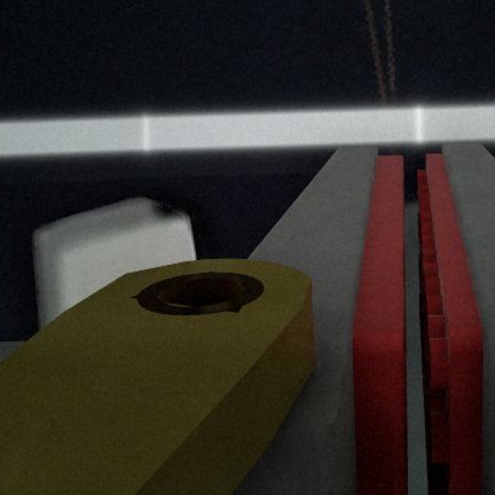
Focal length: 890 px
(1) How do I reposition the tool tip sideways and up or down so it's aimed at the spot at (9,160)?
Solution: Adjust 57 mm to the left and 6 mm up.
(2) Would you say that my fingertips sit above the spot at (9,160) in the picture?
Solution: No.
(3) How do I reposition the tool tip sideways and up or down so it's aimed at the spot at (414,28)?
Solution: Adjust 0 mm to the right and 24 mm up.
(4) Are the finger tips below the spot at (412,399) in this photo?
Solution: No.
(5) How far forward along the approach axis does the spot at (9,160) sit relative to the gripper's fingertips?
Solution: 21 mm or so.
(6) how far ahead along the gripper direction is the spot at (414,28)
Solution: 27 mm in the pointing direction.
